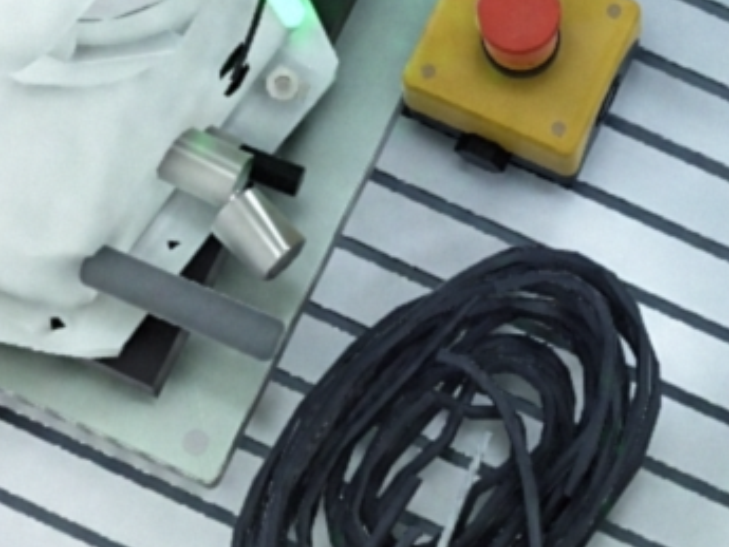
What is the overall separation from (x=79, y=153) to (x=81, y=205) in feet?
0.073

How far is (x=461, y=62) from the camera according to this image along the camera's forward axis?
1.883 meters

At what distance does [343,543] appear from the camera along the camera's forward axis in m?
1.887

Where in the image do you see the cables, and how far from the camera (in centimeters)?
[514, 429], 186.3 centimeters

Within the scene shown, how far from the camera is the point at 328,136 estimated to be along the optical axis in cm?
192.1

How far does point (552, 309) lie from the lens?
1893 mm

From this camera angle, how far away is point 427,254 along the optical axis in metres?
1.925

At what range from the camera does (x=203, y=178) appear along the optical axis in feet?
6.050

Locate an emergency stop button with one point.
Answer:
(539, 83)

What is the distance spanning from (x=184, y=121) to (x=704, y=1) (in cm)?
23.7

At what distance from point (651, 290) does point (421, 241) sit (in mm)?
94

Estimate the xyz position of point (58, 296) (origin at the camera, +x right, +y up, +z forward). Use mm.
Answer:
(-119, -9, 1876)

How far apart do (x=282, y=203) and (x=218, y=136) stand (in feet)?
0.175

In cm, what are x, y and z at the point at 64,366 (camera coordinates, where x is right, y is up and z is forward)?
(-11.8, -3.7, 190.7)

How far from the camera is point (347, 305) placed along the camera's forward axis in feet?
6.308

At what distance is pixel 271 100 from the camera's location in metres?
1.898
